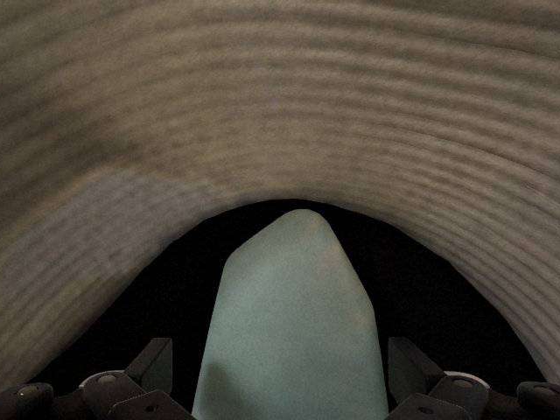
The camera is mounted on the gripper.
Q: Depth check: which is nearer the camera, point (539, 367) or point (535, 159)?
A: Point (535, 159) is closer to the camera.
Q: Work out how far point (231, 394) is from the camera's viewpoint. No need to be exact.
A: 6 inches from the camera.
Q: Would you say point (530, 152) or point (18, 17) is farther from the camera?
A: Point (530, 152), by depth.
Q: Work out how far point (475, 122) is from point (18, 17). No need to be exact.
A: Best guess: 6 inches.
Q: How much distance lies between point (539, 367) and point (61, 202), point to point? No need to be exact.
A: Close to 10 inches.
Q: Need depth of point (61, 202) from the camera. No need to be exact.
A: It's about 6 inches away.
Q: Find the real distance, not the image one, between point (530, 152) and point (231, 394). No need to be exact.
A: Around 6 inches, point to point.
